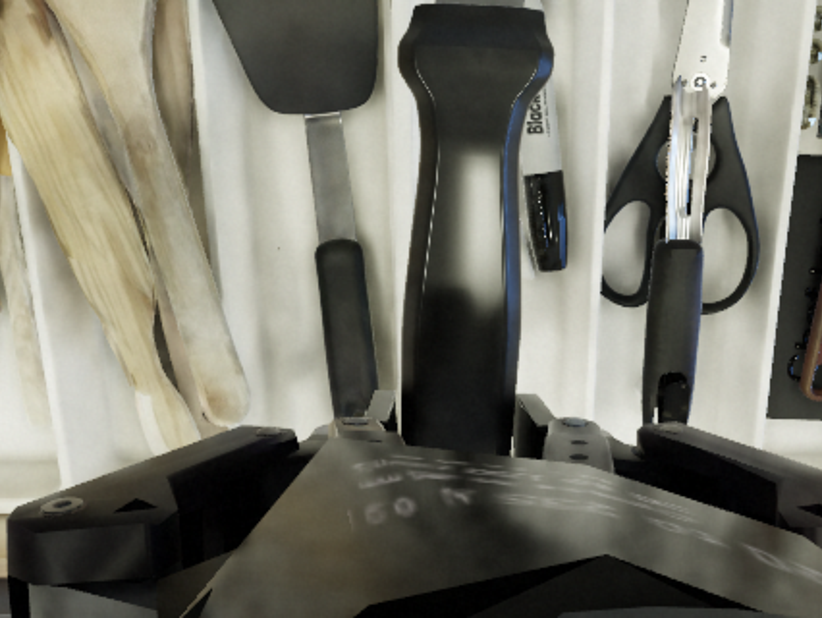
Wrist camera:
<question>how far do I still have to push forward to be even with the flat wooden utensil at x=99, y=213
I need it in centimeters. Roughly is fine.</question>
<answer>Looks like 15 centimeters.</answer>
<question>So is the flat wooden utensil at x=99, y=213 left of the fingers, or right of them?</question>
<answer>Going by the photo, left.</answer>
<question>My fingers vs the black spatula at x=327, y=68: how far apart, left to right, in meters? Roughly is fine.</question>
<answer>0.06 meters left to line up with the black spatula at x=327, y=68.</answer>
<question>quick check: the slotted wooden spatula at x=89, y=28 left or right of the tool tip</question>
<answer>That's left.</answer>
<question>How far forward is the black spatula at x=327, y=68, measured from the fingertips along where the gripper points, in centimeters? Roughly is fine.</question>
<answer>16 centimeters along the approach axis.</answer>
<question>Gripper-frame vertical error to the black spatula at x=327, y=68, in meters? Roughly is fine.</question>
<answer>In the tool frame, the vertical correction needed to align with the black spatula at x=327, y=68 is 0.14 meters up.</answer>
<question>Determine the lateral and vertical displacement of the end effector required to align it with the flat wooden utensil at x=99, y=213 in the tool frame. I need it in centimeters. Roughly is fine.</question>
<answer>The alignment correction needed for the flat wooden utensil at x=99, y=213 in the tool frame is 17 centimeters left and 7 centimeters up.</answer>
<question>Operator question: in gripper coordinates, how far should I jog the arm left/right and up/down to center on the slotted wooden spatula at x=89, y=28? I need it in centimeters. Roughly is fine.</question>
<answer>The alignment correction needed for the slotted wooden spatula at x=89, y=28 in gripper coordinates is 15 centimeters left and 14 centimeters up.</answer>
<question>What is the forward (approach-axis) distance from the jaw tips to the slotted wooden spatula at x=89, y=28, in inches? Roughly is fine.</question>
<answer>The slotted wooden spatula at x=89, y=28 is 4 inches ahead.</answer>
